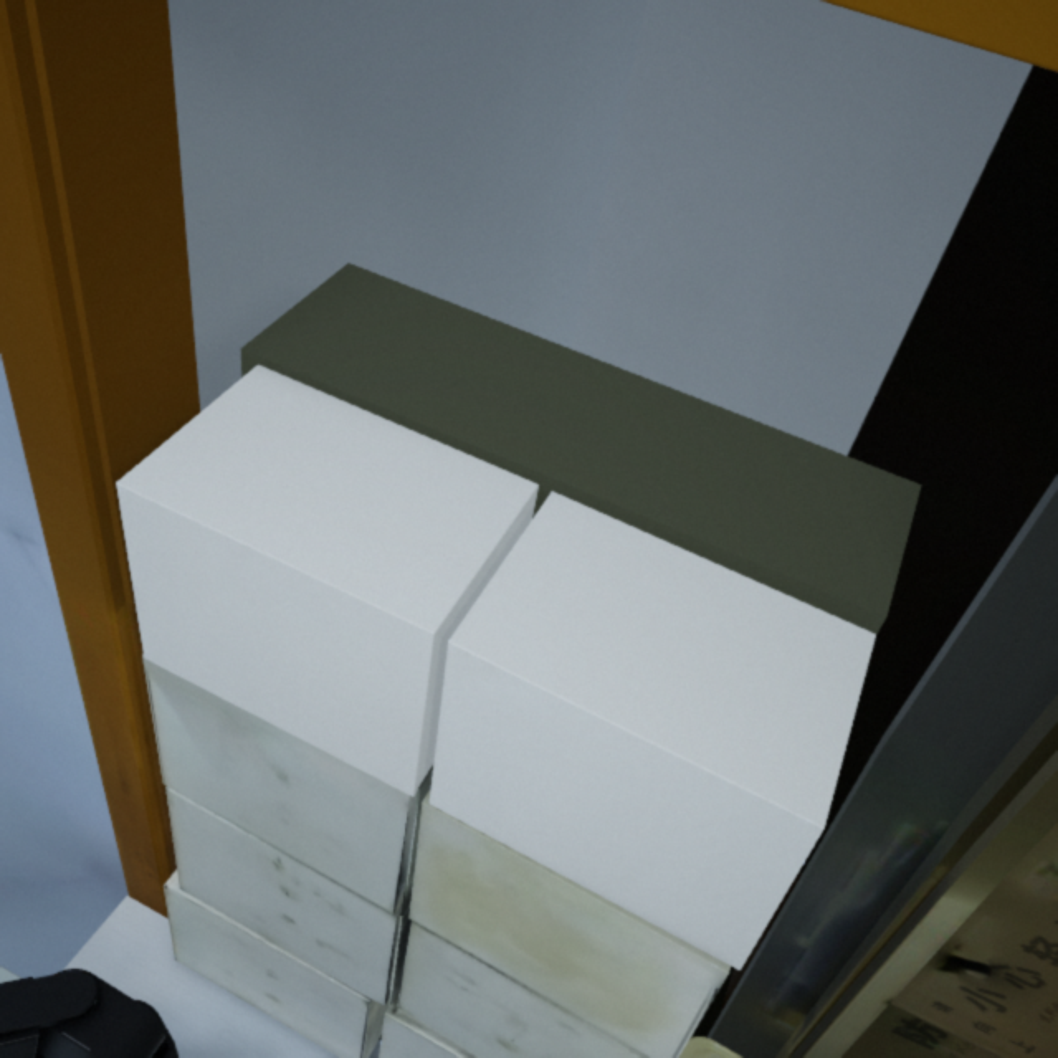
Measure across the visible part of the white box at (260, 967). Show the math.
Physical size ≈ 30.3 cm
Endpoints: (167, 909), (377, 1041)
Size in the image = √((377 − 167)² + (1041 − 909)²) = 248 px
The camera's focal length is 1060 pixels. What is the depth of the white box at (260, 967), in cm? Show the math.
Depth = focal length × physical size / size in the image = 1060 × 30.3 / 248 = 129.5 cm
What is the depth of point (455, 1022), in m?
1.14
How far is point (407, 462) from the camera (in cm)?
89.0
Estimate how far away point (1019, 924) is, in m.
0.95
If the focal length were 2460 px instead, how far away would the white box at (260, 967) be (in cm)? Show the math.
Depth = focal length × physical size / size in the image = 2460 × 30.3 / 248 = 300.6 cm
